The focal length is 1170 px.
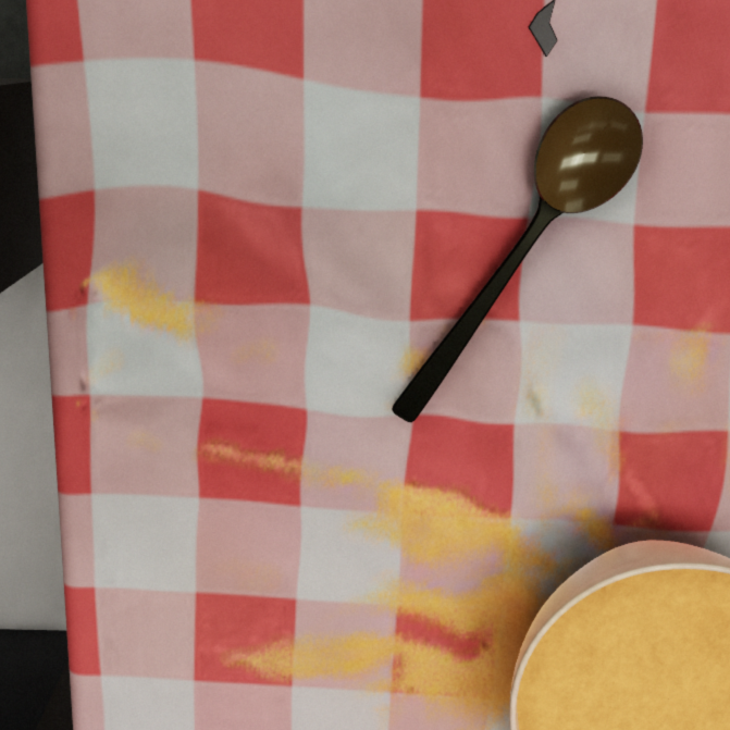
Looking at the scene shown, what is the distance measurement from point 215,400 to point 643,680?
0.19m

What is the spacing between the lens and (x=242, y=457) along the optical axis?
458 millimetres

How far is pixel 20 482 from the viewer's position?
3.465ft

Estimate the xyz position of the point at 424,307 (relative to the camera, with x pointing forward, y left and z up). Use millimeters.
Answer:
(443, -22, 22)

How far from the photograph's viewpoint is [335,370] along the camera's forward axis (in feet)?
1.47

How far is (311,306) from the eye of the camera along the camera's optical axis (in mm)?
442

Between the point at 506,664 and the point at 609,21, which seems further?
the point at 506,664

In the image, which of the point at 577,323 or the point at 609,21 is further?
the point at 577,323

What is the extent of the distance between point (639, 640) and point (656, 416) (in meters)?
0.09

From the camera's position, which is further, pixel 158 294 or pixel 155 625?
pixel 155 625

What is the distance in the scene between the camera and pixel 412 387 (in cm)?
44.6

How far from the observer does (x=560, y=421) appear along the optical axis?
455mm

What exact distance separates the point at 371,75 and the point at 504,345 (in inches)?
4.34

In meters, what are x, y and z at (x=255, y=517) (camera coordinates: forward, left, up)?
(0.465, 0.044, -0.061)

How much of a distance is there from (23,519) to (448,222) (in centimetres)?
74.5

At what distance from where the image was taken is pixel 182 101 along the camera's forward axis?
423 mm

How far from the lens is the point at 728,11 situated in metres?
0.42
